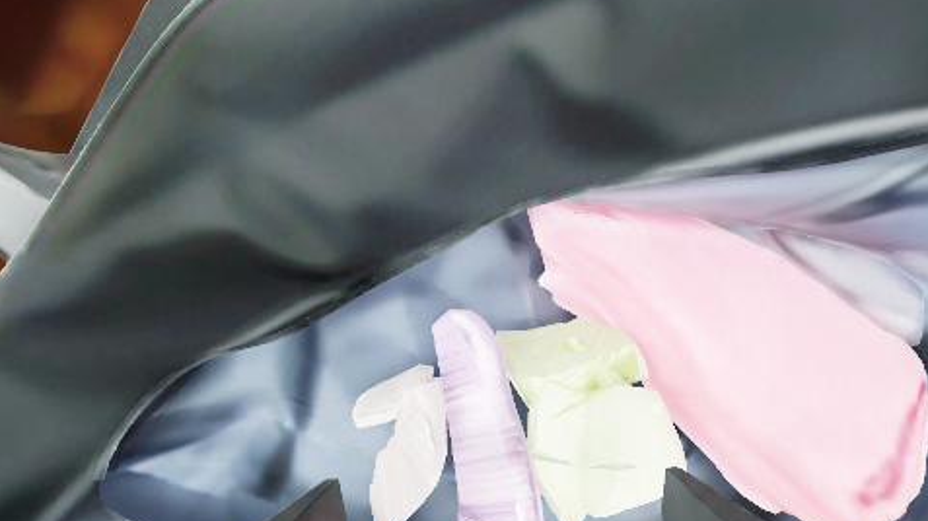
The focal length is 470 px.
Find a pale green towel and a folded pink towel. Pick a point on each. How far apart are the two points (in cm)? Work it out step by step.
Pale green towel: pixel (586, 467), depth ≈ 21.9 cm
Folded pink towel: pixel (804, 448), depth ≈ 20.3 cm
Difference in the image plane ≈ 9.2 cm
Depth difference = 21.9 - 20.3 = 1.6 cm
Distance = sqrt(difference in the image plane^2 + depth difference^2) = sqrt(9.2^2 + 1.6^2) = 9.3 cm
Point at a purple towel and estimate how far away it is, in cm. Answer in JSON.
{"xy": [502, 451], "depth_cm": 21.8}
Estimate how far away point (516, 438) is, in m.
0.22
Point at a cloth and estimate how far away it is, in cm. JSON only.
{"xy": [886, 300], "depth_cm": 21.8}
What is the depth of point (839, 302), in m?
0.22
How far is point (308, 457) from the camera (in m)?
0.26
